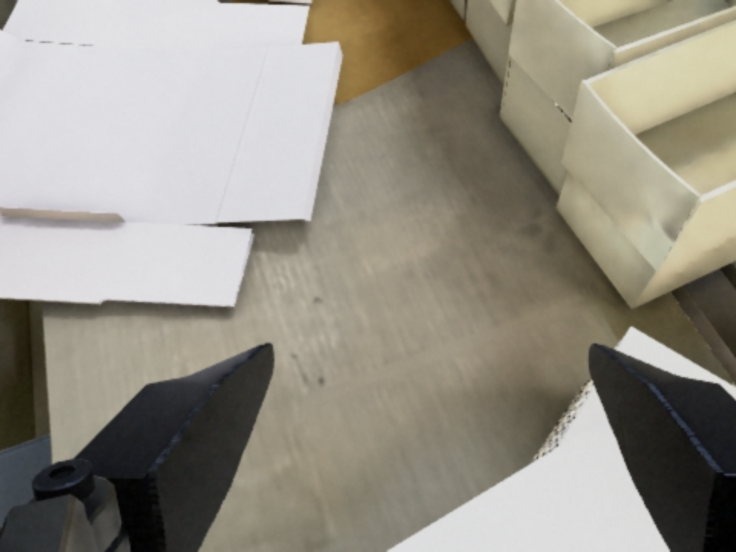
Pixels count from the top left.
<question>Tell me the sideways distance I'd have to cover to line up with the spot at (x=434, y=377). (in mm)</question>
<answer>3 to the right</answer>
<question>Tell me the sideways distance I'd have to cover to line up with the spot at (x=657, y=77). (in mm)</question>
<answer>110 to the right</answer>
<question>Tell me the along-axis distance from the gripper's tips to the spot at (x=434, y=377). (in mm) Digits only.</question>
<answer>141</answer>
<question>Along the approach direction, how far must the gripper still advance to reach the spot at (x=657, y=77)? (in mm) Digits only.</question>
<answer>169</answer>
